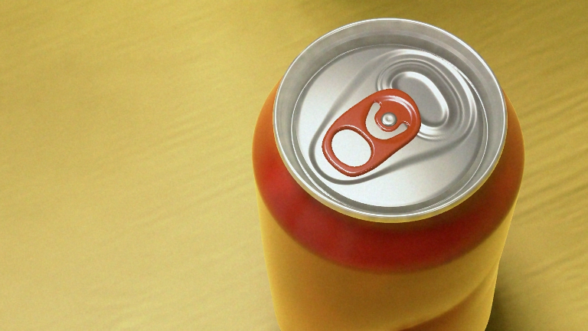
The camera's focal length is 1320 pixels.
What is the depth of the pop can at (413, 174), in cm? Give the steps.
Real size ≈ 6.3 cm
Edge pixels: (253, 174), (523, 174)
Apparent size = 523 − 253 = 270 px
Distance from the camera = focal length × real size / apparent size = 1320 × 6.3 / 270 = 30.8 cm
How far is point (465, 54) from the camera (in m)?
0.312
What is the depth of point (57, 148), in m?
0.435
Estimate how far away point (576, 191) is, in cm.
41.7
